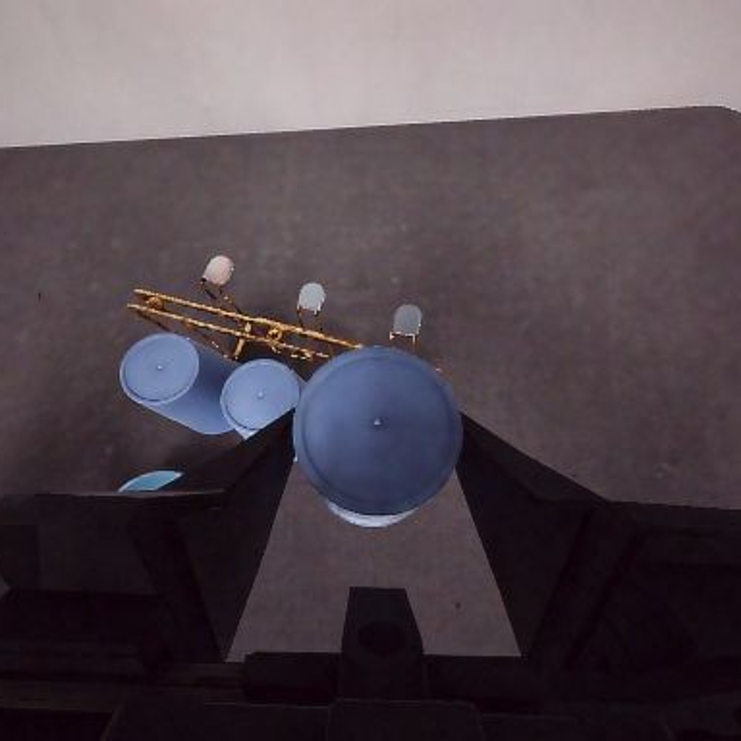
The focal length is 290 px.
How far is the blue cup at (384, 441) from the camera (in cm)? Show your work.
Real size ≈ 5.5 cm
Endpoints: (315, 372), (436, 493)
Size in pixels = sqrt((436 - 315)^2 + (493 - 372)^2) = 171 px
Depth = focal length * real size / size in pixels = 290 * 5.5 / 171 = 9.3 cm
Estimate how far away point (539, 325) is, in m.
0.374
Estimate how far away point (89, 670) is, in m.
0.050
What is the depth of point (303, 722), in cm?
2.8
